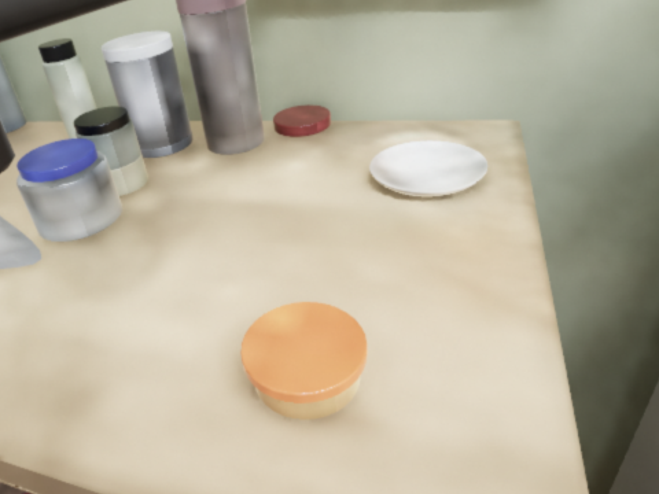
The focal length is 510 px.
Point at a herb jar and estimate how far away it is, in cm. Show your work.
Pixel: (66, 65)
Endpoints: (52, 93), (87, 81)
Size in the image = √((87 - 52)² + (93 - 81)²) = 37 px
Physical size ≈ 5.0 cm
Depth = focal length · physical size / size in the image = 510 · 5.0 / 37 = 68.9 cm
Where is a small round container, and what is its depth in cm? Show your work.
Pixel: (315, 358)
Endpoints: (241, 360), (366, 360)
Size in the image = 366 - 241 = 125 px
Physical size ≈ 7.3 cm
Depth = focal length · physical size / size in the image = 510 · 7.3 / 125 = 29.8 cm
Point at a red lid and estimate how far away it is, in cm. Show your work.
Pixel: (308, 124)
Endpoints: (273, 124), (330, 118)
Size in the image = √((330 - 273)² + (124 - 118)²) = 57 px
Physical size ≈ 7.3 cm
Depth = focal length · physical size / size in the image = 510 · 7.3 / 57 = 65.3 cm
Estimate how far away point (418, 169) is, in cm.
52.8
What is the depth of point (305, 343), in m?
0.312
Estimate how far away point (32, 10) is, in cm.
22.5
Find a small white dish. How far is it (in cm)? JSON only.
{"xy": [422, 166], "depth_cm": 53.2}
